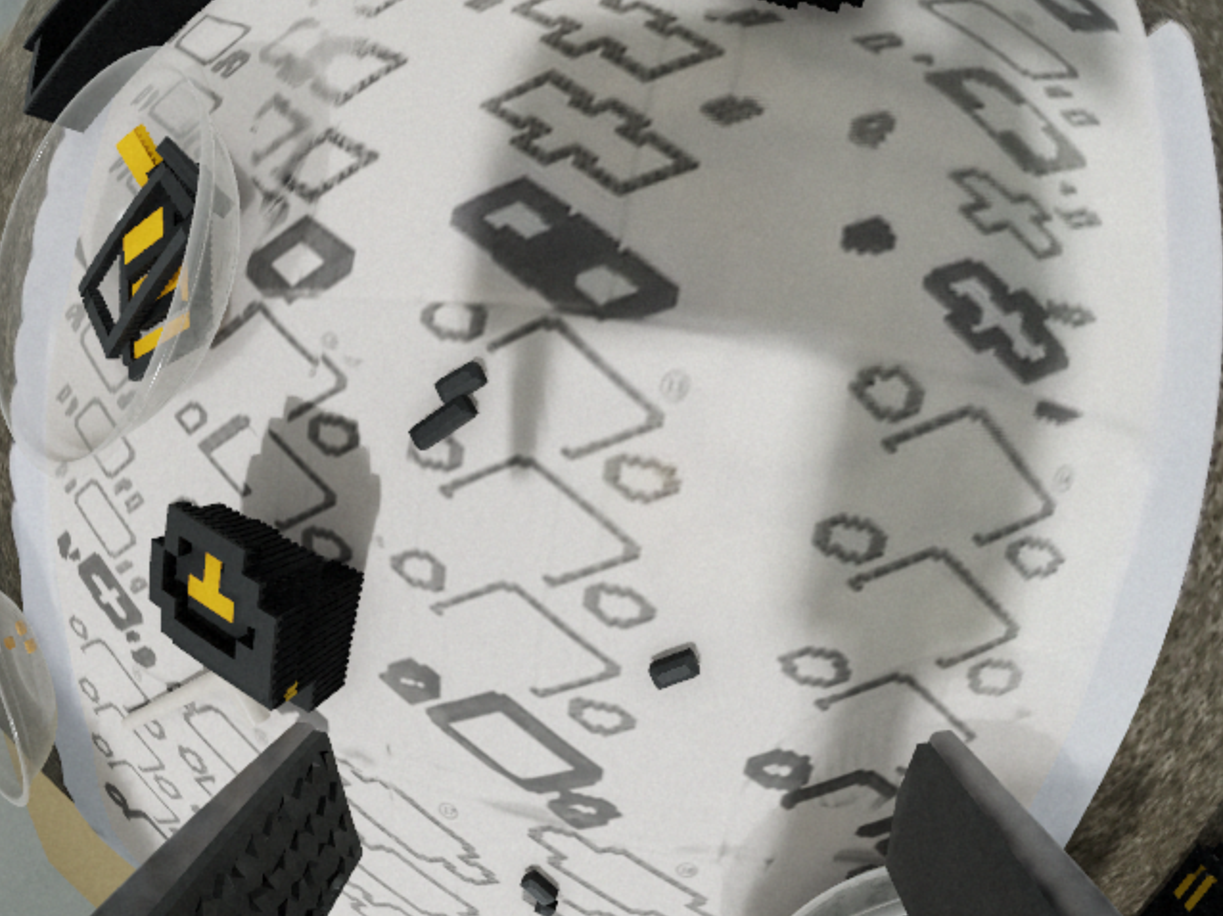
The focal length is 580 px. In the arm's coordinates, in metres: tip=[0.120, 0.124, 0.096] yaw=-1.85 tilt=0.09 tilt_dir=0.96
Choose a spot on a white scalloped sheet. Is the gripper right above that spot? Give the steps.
White scalloped sheet: at (1170, 556)
Going straight down, the gripper lands at: (660, 610)
Offset right in the image: about 0.184 m
Offset up in the image: about 0.017 m
Image right, in the arm's axes = (cos(yaw), sin(yaw)) = (cos(-1.85), sin(-1.85)) = (-0.276, -0.961)
Image up, in the arm's axes = (-sin(yaw), cos(yaw)) = (0.961, -0.276)
Move = offset right * image right + offset up * image up = 0.184 * (-0.276, -0.961) + 0.017 * (0.961, -0.276) = (-0.034, -0.182) m
New position = tip + move = (0.120, 0.124) + (-0.034, -0.182) = (0.086, -0.058) m
Distance to move = sqrt((-0.034)^2 + (-0.182)^2) = 0.185 m
Lined up (within 0.02 m)? 0.185 >= 0.02, so no
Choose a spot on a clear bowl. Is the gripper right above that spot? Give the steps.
Clear bowl: at (16, 675)
Going straight down, the gripper lands at: (660, 610)
Offset right in the image: about -0.340 m
Offset up in the image: about -0.056 m
Image right, in the arm's axes = (cos(yaw), sin(yaw)) = (cos(-1.85), sin(-1.85)) = (-0.276, -0.961)
Image up, in the arm's axes = (-sin(yaw), cos(yaw)) = (0.961, -0.276)
Move = offset right * image right + offset up * image up = -0.340 * (-0.276, -0.961) + (-0.056) * (0.961, -0.276) = (0.040, 0.342) m
New position = tip + move = (0.120, 0.124) + (0.040, 0.342) = (0.160, 0.466) m
Distance to move = sqrt(0.040^2 + 0.342^2) = 0.344 m
Lined up (within 0.02 m)? 0.344 >= 0.02, so no
